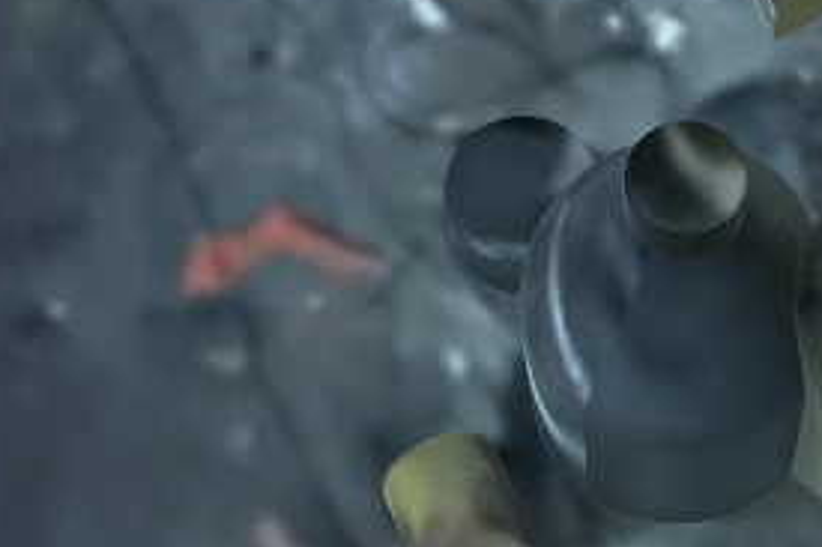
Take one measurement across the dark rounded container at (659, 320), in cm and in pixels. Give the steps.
Real size ≈ 6.0 cm
Edge pixels: (520, 311), (794, 329)
Size in the image = √((794 − 520)² + (329 − 311)²) = 275 px
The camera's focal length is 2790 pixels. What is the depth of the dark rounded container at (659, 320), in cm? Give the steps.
Depth = focal length × real size ÷ size in the image = 2790 × 6.0 ÷ 275 = 60.9 cm
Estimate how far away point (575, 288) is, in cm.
56.3
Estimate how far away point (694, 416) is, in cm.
57.1
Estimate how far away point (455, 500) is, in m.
0.623
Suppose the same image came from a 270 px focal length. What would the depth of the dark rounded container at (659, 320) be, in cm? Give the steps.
Depth = focal length × real size ÷ size in the image = 270 × 6.0 ÷ 275 = 5.9 cm
